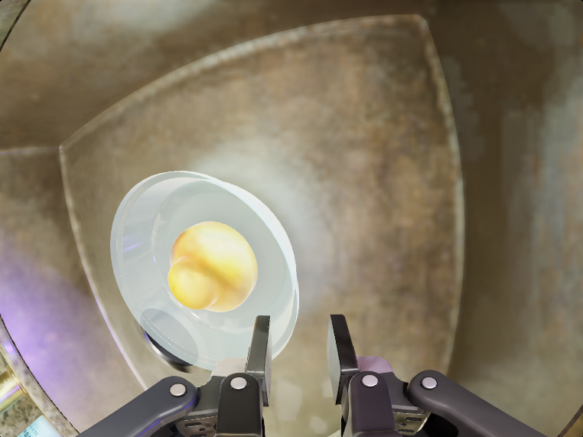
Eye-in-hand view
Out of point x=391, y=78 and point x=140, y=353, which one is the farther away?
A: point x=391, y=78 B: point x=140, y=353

B

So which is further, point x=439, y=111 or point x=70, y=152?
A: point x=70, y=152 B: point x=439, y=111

A

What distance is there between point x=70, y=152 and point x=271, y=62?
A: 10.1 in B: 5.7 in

A

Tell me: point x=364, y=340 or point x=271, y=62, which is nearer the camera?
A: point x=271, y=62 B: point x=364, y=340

A

